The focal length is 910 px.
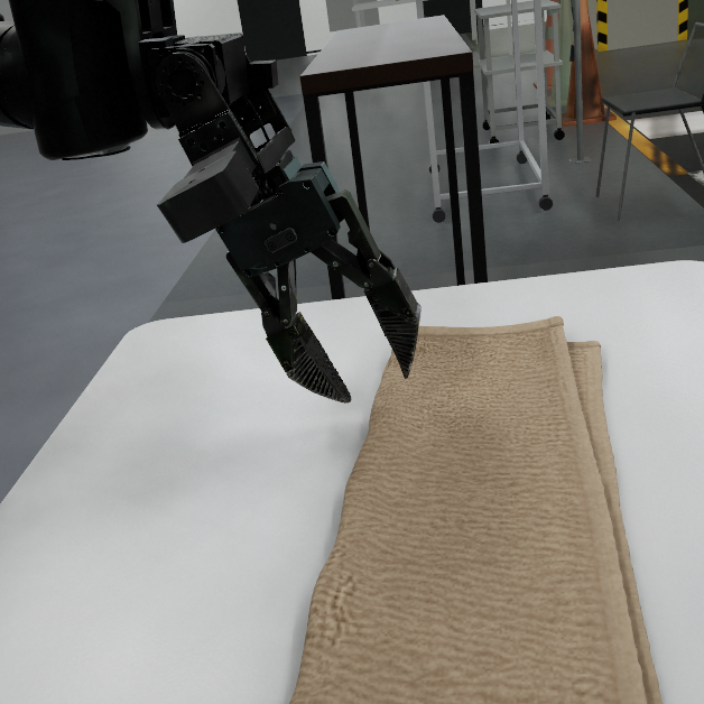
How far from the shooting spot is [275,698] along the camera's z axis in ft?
1.463

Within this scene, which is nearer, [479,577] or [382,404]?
[479,577]

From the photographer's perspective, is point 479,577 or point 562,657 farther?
point 479,577

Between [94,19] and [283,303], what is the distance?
225 mm

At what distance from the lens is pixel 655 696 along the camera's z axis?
0.411 meters

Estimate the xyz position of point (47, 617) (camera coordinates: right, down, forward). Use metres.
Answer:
(-0.180, 0.157, 0.531)

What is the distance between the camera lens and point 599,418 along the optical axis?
0.648m

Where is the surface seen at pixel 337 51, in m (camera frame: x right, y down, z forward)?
(-0.033, -0.702, 2.156)

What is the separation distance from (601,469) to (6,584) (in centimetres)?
38.5

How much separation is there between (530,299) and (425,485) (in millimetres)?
346

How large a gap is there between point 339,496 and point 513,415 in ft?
0.474

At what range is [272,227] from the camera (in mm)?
628

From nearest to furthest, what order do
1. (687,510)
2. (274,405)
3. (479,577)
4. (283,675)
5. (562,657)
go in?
(562,657)
(283,675)
(479,577)
(687,510)
(274,405)

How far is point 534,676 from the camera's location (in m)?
0.422

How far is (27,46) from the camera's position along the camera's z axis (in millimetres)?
593

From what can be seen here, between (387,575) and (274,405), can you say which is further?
(274,405)

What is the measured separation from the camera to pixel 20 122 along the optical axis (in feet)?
2.154

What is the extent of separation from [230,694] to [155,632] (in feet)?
0.239

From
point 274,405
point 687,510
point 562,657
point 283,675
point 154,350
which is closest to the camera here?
point 562,657

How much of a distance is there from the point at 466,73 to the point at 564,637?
147.0cm

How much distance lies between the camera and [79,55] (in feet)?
1.942

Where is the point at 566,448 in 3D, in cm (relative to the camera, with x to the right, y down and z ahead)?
(14.0, 6.3, 60.0)

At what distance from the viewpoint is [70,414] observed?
792 millimetres
